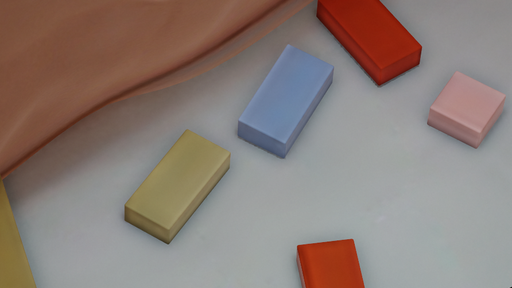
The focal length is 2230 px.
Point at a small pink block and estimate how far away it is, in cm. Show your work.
Location: (457, 111)
Edges: (438, 95), (494, 123)
Apparent size = √((494 − 438)² + (123 − 95)²) = 63 px
Actual size ≈ 3.3 cm
Depth = focal length × actual size / apparent size = 2230 × 3.3 / 63 = 116.8 cm
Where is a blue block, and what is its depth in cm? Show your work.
Location: (291, 99)
Edges: (260, 85), (310, 116)
Apparent size = √((310 − 260)² + (116 − 85)²) = 59 px
Actual size ≈ 3.1 cm
Depth = focal length × actual size / apparent size = 2230 × 3.1 / 59 = 117.2 cm
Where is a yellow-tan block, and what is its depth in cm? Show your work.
Location: (163, 195)
Edges: (141, 230), (212, 142)
Apparent size = √((212 − 141)² + (230 − 142)²) = 113 px
Actual size ≈ 6.0 cm
Depth = focal length × actual size / apparent size = 2230 × 6.0 / 113 = 118.4 cm
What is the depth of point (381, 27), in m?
1.18
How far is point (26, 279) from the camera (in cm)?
108.4
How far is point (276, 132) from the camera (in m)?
1.14
